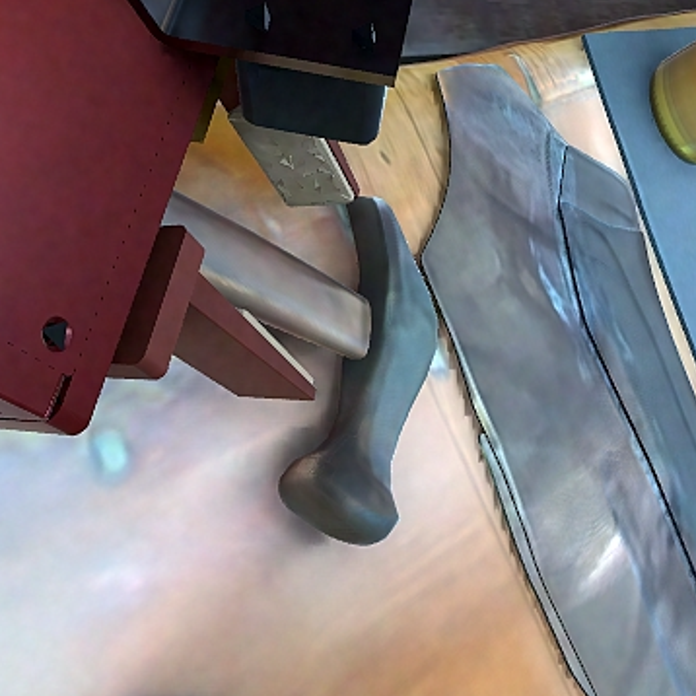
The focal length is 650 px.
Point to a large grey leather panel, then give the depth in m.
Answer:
(541,210), 0.288 m

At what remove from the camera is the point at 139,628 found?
161 millimetres

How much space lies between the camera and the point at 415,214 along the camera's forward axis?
0.251 metres

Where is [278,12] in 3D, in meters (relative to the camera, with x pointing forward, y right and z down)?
(0.098, -0.010, -0.050)

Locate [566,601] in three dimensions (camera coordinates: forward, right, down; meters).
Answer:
(0.241, 0.081, 0.094)

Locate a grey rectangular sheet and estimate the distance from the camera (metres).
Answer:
(695, 234), 0.362 metres

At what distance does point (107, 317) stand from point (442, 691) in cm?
17.7

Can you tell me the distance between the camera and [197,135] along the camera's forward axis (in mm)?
112

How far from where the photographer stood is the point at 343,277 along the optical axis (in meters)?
0.225

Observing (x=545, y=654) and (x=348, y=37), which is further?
(x=545, y=654)

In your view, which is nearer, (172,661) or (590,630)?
(172,661)

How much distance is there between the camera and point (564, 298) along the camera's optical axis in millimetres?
283

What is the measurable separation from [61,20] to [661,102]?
0.360m

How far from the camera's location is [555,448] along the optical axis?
257 millimetres

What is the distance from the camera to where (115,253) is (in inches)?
3.51

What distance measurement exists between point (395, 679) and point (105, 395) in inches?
4.83

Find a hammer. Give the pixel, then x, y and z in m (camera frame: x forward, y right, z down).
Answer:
[356,327], at (0.198, 0.003, -0.006)

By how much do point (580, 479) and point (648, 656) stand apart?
7.4 centimetres

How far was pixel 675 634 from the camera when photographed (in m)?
0.271

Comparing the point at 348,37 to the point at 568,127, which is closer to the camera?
the point at 348,37
